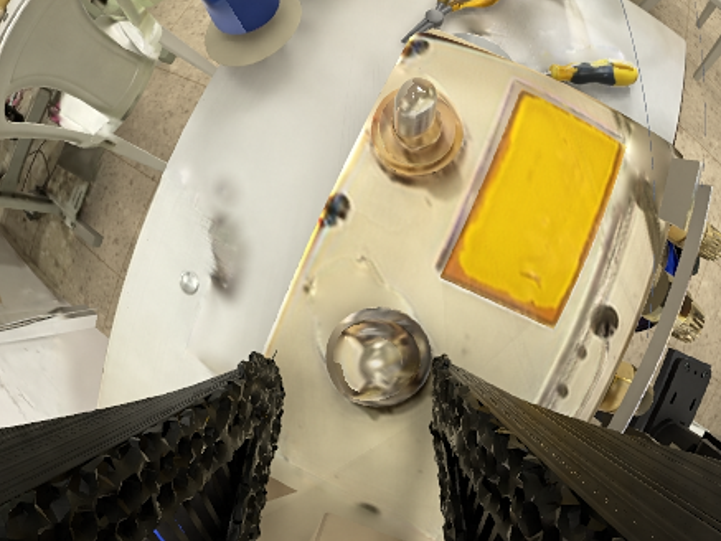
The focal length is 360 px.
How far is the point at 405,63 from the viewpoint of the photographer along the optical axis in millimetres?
93

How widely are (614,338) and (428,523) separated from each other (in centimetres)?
8.1

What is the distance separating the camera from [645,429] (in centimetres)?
27.9

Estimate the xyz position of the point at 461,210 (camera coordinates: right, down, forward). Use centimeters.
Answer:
(2.6, -1.6, 9.2)

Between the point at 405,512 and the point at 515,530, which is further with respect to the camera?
the point at 405,512

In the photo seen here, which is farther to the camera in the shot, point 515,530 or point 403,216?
point 403,216

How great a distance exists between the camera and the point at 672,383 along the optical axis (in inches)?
10.59

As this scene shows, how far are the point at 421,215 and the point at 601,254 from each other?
0.054 metres

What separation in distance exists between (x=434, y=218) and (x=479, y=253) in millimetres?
15

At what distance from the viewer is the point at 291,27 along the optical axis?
0.283 m

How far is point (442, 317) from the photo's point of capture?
93 mm

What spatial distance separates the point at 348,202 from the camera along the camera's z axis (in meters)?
0.096

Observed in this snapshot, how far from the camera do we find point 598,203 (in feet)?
0.281

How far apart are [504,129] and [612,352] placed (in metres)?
0.073

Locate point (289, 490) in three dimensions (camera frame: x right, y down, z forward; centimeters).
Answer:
(-2.3, 7.0, 9.9)

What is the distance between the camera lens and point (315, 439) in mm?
97

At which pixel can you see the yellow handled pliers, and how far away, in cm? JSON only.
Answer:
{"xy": [436, 17], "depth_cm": 29.4}
